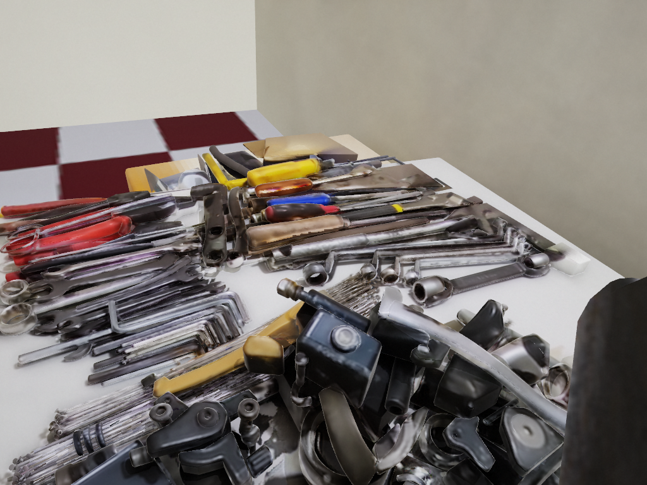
the amber screwdriver @ (296, 188) range from camera:
494 mm
point-to-point distance the brake caliper @ (236, 460)–the black red screwdriver @ (284, 209):
258 mm
nearest pick (the spot at pixel (452, 223), the bicycle component @ (512, 368)):
the bicycle component @ (512, 368)
